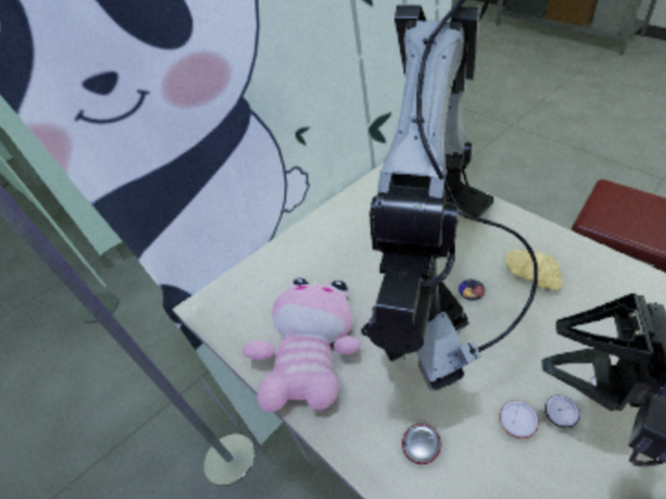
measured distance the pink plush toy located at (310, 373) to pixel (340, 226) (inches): 13.6
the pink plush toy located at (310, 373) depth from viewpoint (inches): 23.7
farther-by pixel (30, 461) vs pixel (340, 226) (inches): 23.3
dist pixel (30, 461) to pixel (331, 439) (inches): 50.6
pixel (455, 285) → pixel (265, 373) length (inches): 13.1
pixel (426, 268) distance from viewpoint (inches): 16.9
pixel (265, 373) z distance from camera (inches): 26.5
